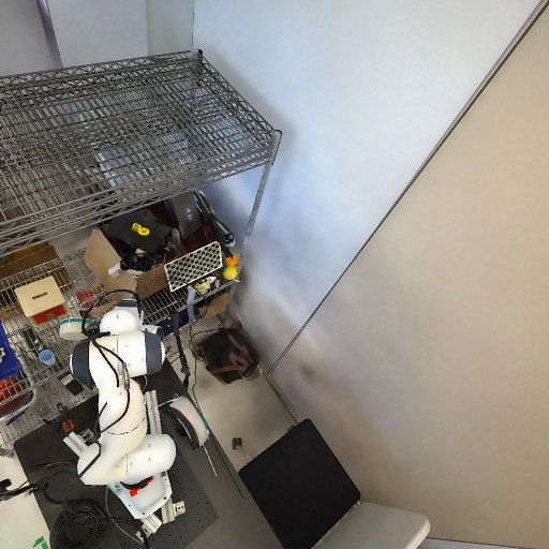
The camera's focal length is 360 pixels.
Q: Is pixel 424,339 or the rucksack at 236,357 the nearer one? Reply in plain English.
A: In this photo, of pixel 424,339 and the rucksack at 236,357, the one closer to the camera is pixel 424,339.
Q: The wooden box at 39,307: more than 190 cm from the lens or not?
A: no
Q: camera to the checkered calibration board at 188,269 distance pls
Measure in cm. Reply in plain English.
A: The depth of the checkered calibration board at 188,269 is 175 cm.
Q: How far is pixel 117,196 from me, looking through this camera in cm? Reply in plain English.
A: Pixel 117,196 has a depth from the camera of 96 cm.
